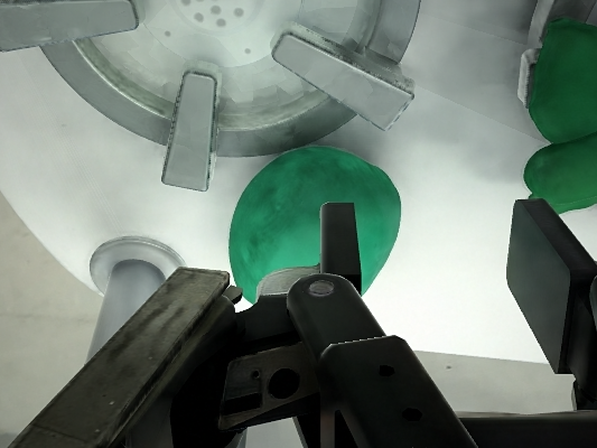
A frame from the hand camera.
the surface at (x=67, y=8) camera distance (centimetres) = 23
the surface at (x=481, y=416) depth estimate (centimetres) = 10
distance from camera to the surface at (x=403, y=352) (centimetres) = 10
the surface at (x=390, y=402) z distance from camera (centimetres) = 9
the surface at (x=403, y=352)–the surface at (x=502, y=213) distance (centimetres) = 22
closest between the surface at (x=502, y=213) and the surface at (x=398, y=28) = surface at (x=398, y=28)
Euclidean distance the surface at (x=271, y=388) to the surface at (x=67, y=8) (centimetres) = 15
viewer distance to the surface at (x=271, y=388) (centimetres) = 12
